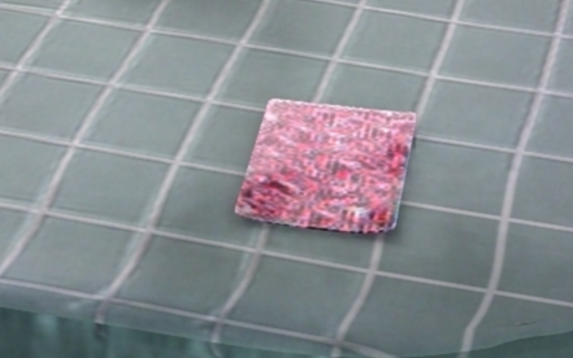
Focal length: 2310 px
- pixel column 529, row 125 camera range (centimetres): 88
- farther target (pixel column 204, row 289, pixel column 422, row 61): pixel column 422, row 61
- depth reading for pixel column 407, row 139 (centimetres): 86
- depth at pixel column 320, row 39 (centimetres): 93
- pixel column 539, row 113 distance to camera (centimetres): 89
